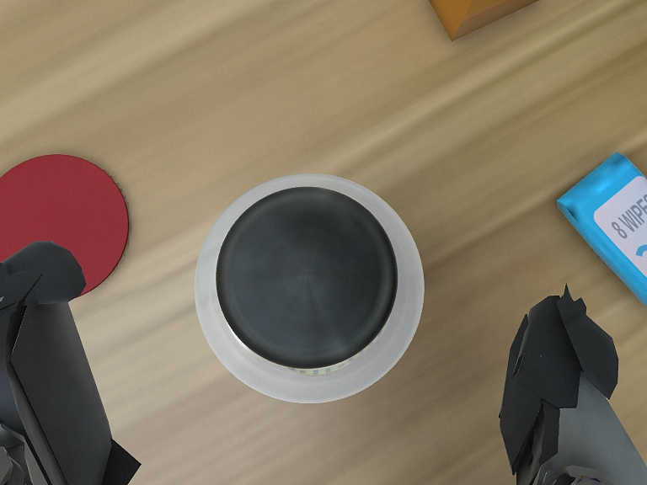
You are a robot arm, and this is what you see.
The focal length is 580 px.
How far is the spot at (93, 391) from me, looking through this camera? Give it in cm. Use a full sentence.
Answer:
Measured from the camera, the spot at (93, 391) is 11.8 centimetres away.
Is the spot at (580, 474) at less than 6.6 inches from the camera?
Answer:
Yes.
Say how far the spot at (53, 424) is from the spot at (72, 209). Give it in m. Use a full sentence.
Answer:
The straight-line distance between the spot at (53, 424) and the spot at (72, 209) is 0.288 metres.
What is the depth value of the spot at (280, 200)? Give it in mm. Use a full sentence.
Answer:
The range from the camera to the spot at (280, 200) is 127 millimetres.
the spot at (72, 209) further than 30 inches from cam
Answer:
No.
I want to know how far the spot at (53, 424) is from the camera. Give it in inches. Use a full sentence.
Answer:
The camera sees the spot at (53, 424) at a depth of 3.7 inches.
